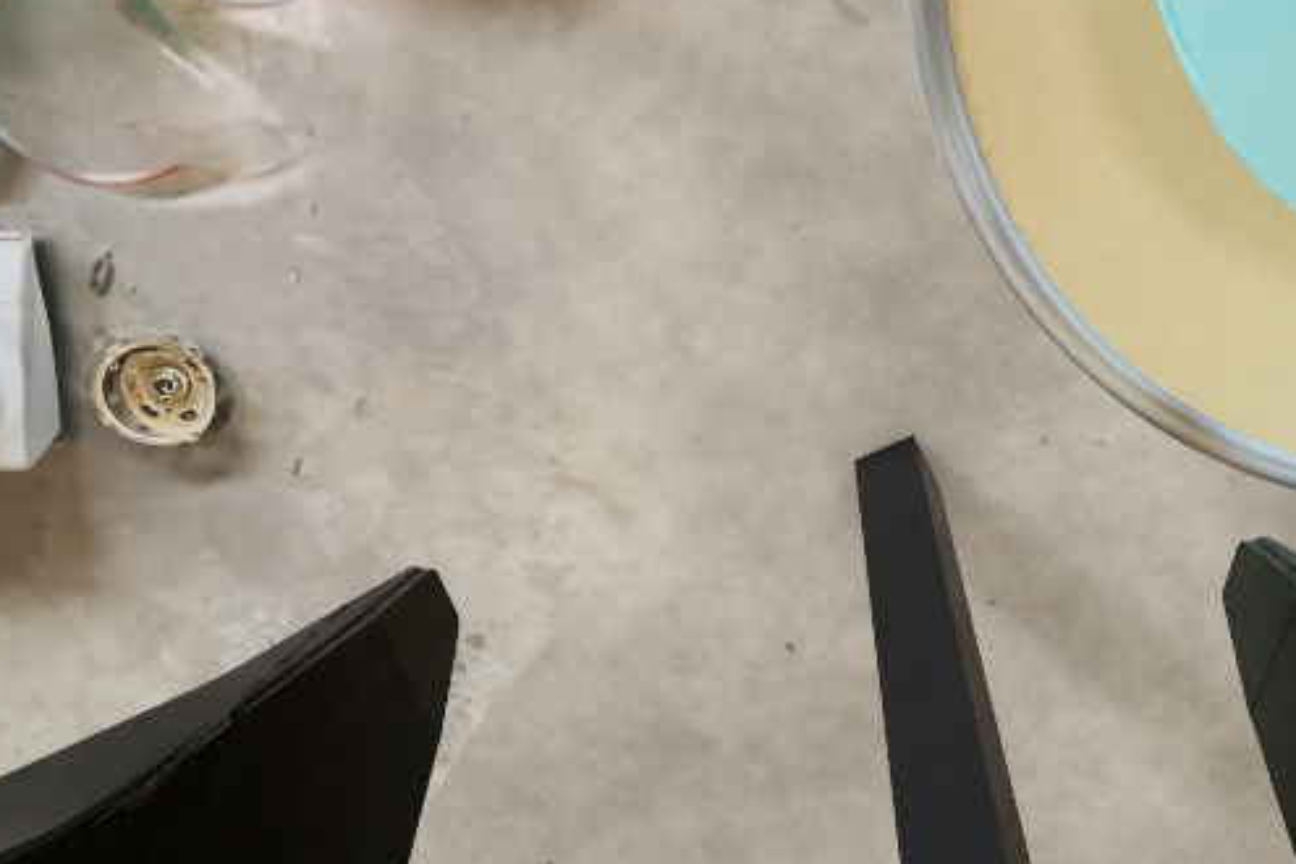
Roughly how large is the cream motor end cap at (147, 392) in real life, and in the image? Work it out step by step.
True span ≈ 8.8 cm
Edges: (92, 392), (214, 392)
Span in the image = 214 - 92 = 122 px
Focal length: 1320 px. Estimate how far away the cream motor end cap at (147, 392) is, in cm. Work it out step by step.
Distance = focal length · true span / span in the image = 1320 · 8.8 / 122 = 95.2 cm
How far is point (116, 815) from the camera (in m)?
0.086
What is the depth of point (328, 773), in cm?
11.7
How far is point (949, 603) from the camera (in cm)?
81.8
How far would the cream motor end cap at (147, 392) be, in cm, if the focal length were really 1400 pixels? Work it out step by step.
Distance = focal length · true span / span in the image = 1400 · 8.8 / 122 = 101.0 cm
